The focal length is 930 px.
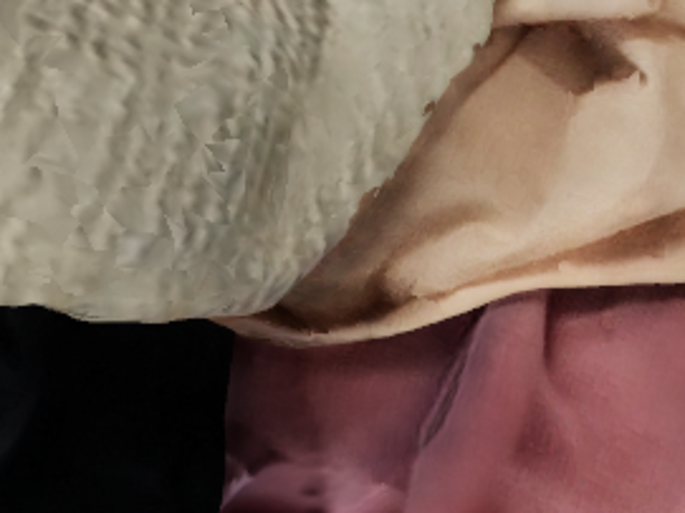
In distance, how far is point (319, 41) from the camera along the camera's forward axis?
0.154 m

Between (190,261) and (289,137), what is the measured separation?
0.088 feet

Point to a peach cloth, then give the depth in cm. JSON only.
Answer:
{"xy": [620, 97], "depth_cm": 15.6}

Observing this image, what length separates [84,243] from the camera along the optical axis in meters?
0.124

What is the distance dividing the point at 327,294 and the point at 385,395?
0.032 m

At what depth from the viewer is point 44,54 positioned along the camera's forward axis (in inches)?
4.85

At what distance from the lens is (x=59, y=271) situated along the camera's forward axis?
0.402 ft

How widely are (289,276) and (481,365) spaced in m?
0.045

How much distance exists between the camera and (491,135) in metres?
0.162

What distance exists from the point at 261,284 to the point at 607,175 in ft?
0.201

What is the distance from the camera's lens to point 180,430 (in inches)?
8.09

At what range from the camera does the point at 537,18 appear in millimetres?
159

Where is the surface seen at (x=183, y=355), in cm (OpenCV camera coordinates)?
(-3.3, 2.0, 20.8)

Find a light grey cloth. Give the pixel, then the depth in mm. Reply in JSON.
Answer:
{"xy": [165, 87], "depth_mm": 131}

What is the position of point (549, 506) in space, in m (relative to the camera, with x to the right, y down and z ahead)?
(0.036, 0.043, 0.163)

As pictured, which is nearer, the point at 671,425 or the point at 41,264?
the point at 41,264

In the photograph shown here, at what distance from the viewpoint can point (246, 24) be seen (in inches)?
5.65
